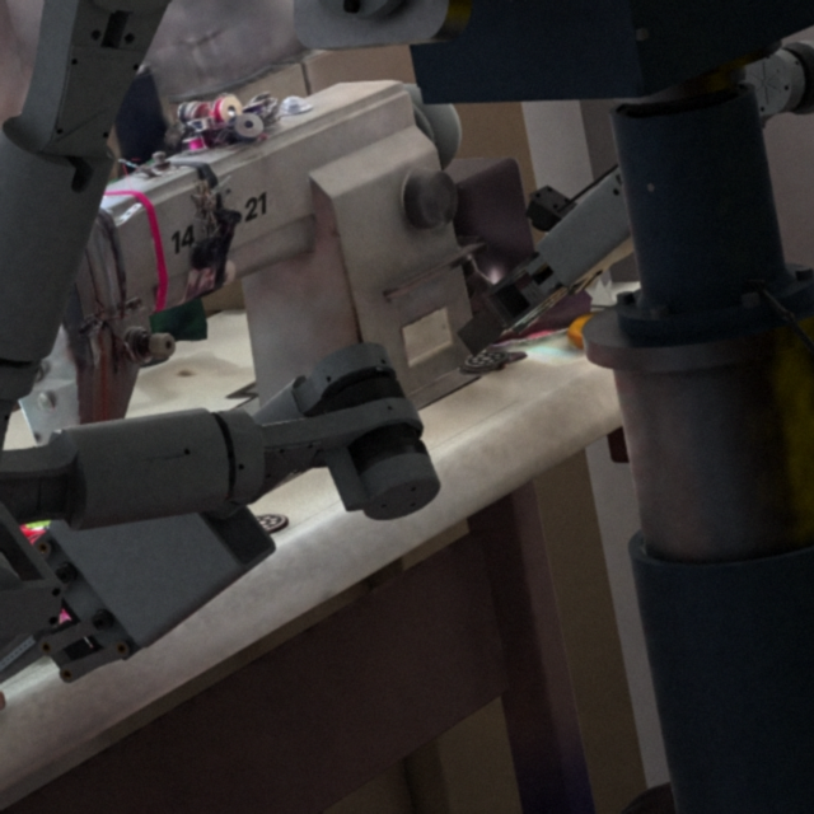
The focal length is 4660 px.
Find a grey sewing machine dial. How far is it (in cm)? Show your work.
Location: (440, 199)
Edge pixels: (430, 169), (430, 230)
Size in the image = 230 - 169 = 61 px
Physical size: about 4.5 cm
Distance = focal length * physical size / size in the image = 4660 * 4.5 / 61 = 343.8 cm
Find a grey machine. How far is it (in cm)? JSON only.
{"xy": [468, 252], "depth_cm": 349.8}
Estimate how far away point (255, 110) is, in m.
3.37
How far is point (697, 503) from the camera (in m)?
2.68
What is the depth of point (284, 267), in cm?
343.2
